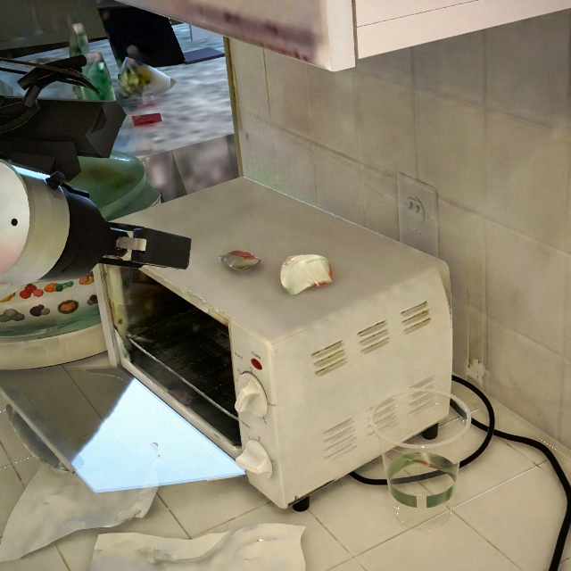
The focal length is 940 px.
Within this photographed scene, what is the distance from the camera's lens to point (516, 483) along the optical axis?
3.025 feet

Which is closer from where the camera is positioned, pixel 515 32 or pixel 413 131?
pixel 515 32

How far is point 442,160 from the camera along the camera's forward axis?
0.98 metres

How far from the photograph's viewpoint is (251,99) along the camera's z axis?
132.6 centimetres

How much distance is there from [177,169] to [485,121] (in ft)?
6.26

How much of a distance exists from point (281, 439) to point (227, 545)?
108 millimetres

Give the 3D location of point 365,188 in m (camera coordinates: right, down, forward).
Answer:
(0.096, -0.116, 1.130)

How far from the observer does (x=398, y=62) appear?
3.264 feet

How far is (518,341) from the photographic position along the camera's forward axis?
37.76 inches

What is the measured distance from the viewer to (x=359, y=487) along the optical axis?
3.073 feet

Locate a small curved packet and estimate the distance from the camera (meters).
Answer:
(300,270), 0.894 meters

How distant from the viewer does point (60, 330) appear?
1.17 metres

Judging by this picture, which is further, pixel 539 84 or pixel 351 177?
pixel 351 177

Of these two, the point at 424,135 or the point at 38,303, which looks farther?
the point at 38,303

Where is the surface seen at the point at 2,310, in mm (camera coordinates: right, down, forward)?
(-345, 30, 1146)

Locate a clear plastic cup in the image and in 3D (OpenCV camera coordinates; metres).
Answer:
(426, 464), at (0.123, 0.156, 0.823)

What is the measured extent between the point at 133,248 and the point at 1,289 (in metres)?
0.11

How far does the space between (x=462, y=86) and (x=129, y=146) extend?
1970mm

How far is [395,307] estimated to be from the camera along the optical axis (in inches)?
34.91
